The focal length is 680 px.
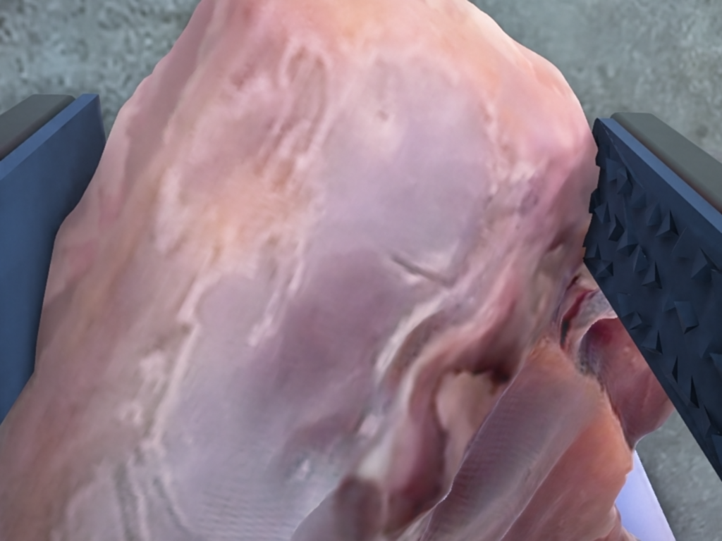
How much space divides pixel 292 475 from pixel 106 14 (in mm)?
89

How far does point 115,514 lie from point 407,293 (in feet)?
0.12

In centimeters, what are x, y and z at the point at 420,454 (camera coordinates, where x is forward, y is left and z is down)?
(8.2, -0.7, 2.2)

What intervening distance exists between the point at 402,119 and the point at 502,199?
0.02 metres

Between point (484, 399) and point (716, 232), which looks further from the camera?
point (484, 399)

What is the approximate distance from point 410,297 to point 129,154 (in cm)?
3.3

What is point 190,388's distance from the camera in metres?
0.07

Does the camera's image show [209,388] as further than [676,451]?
No

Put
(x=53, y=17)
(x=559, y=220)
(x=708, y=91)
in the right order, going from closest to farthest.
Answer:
(x=559, y=220) < (x=53, y=17) < (x=708, y=91)

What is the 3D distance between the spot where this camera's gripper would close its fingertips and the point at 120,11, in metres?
0.06

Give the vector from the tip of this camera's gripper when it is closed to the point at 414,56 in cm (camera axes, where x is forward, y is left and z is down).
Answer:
(-2.2, -0.8, -0.9)

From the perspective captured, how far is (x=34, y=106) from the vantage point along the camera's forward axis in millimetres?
83

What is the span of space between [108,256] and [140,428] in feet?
0.06

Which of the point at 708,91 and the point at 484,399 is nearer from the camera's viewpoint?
the point at 484,399

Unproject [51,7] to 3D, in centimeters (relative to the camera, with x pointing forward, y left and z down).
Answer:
(11.8, 5.3, -4.5)

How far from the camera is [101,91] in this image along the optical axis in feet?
0.40

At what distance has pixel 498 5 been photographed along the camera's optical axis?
5.21 inches

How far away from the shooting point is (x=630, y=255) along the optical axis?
7.8cm

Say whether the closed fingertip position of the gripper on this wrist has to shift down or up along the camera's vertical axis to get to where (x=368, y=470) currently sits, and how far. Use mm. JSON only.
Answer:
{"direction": "down", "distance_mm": 36}

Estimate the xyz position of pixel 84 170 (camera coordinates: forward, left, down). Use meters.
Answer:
(0.083, 0.033, -0.012)

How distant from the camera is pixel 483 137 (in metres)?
0.08

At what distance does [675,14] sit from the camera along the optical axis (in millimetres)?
140

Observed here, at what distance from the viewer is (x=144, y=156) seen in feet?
0.23

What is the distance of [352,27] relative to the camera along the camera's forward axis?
0.227 ft

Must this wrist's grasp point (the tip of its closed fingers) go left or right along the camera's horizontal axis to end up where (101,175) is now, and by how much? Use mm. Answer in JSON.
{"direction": "left", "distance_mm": 25}

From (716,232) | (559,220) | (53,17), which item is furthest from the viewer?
(53,17)

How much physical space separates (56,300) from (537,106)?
0.06m
